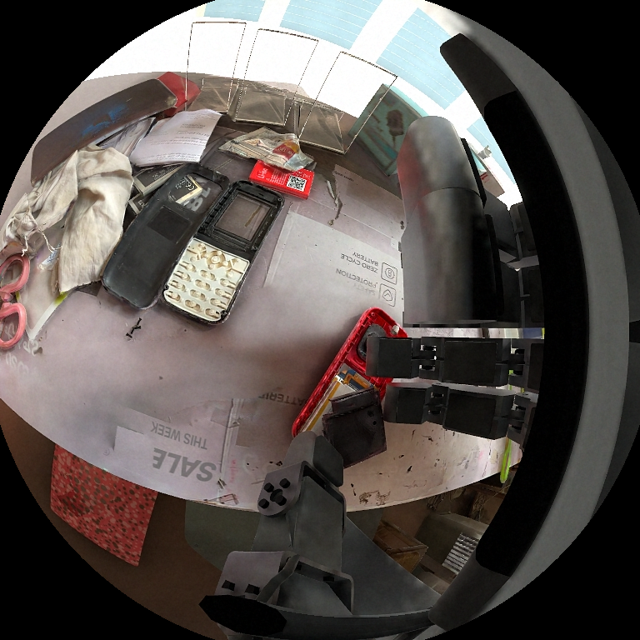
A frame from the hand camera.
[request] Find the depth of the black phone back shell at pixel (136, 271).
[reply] 11.6 centimetres
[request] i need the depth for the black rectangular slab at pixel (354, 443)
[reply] 12.0 centimetres
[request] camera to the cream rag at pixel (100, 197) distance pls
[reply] 9.0 centimetres
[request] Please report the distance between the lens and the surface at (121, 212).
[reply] 11.2 centimetres
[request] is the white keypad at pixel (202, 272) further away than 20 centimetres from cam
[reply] no
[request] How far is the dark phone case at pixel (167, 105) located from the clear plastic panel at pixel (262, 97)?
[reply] 9.3 centimetres
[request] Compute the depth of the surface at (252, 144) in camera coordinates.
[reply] 16.5 centimetres
